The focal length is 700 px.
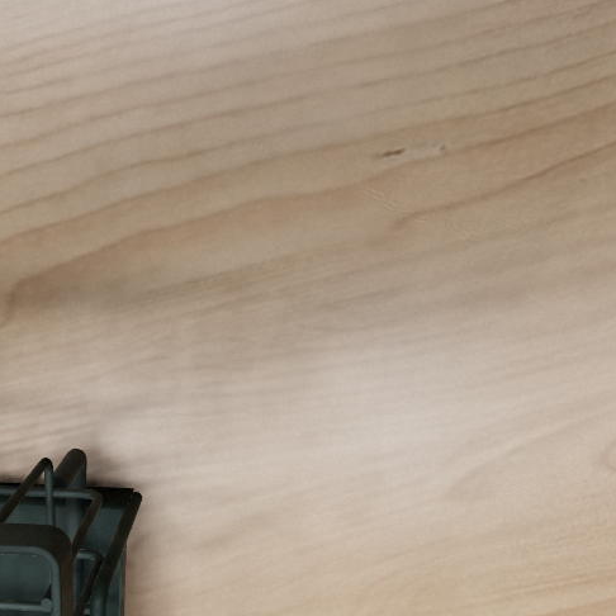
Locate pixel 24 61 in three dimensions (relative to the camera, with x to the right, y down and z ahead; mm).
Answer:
(-88, -76, 209)

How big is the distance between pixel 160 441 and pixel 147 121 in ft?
0.347

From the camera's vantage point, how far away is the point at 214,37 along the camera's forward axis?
0.212m

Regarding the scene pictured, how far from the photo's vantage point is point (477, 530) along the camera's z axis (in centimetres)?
24.6

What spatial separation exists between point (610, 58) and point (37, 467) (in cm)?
20.1

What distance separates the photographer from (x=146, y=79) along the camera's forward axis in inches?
8.37

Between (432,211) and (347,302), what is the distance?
3.8cm

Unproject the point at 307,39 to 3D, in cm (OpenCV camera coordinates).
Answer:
(-0.2, -7.9, 21.4)

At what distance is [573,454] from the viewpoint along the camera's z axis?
0.797 ft

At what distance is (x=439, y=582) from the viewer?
0.249m

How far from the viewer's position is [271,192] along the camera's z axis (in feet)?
0.726

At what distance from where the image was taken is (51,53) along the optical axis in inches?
8.24

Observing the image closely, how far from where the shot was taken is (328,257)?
8.90 inches

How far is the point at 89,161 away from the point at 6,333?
2.53 inches

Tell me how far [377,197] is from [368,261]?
0.020 metres

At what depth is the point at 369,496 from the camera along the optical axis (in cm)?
24.2

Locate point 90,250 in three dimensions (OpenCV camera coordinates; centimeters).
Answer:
(-7.1, -1.9, 22.1)
